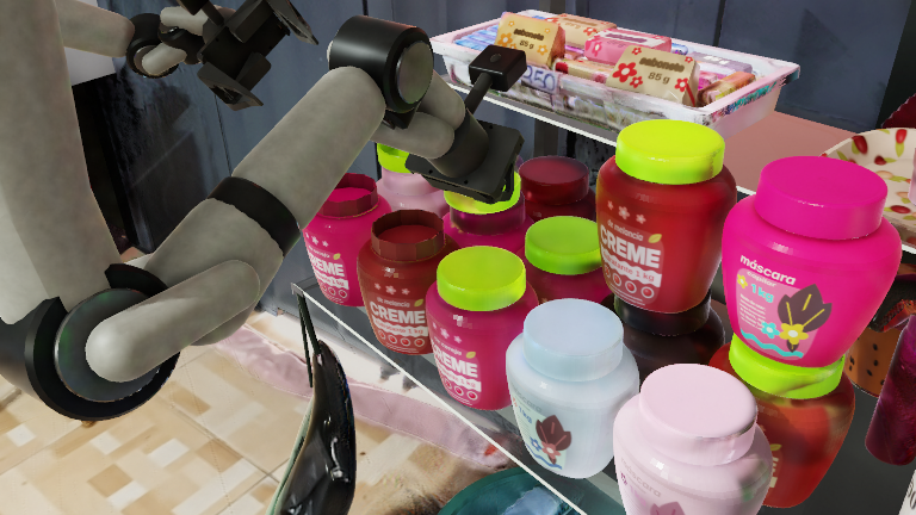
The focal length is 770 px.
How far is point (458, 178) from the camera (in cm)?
70.8
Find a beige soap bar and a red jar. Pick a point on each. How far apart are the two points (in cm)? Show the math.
Beige soap bar: at (649, 76), depth ~ 78.5 cm
Red jar: at (660, 273), depth ~ 65.4 cm
Offset across the image ~ 19.9 cm
Depth offset = 78.5 - 65.4 = 13.1 cm
Distance = sqrt(offset across the image**2 + depth offset**2) = sqrt(19.9**2 + 13.1**2) = 23.8 cm
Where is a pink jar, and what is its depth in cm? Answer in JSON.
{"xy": [829, 291], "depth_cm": 55.4}
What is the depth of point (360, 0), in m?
1.438
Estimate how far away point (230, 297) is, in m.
0.454
